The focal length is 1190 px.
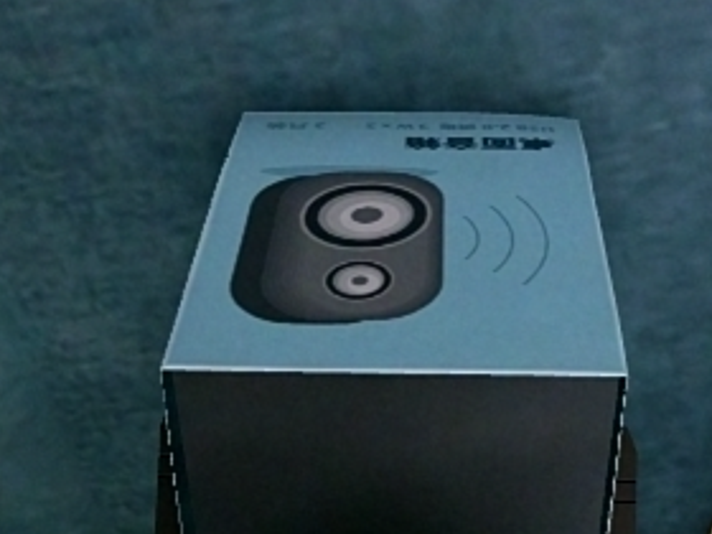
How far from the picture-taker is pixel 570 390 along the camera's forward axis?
0.588 feet

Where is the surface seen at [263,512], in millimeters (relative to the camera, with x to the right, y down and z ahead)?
(-15, 41, 198)

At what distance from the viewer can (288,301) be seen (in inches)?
7.63

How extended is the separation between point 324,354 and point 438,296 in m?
0.023

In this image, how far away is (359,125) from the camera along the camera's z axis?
242 mm

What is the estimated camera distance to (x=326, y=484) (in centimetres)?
19.4

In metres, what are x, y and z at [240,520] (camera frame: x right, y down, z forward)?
(-0.019, 0.042, 0.200)

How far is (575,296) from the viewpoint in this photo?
0.629 feet

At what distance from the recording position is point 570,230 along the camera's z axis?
208 millimetres

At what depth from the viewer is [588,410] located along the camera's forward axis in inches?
7.14

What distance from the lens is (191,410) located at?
18.6 cm

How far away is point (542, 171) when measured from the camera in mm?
225

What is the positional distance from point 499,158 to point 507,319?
0.051m

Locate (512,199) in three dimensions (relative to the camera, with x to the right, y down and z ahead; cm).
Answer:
(2.9, -1.2, 21.7)
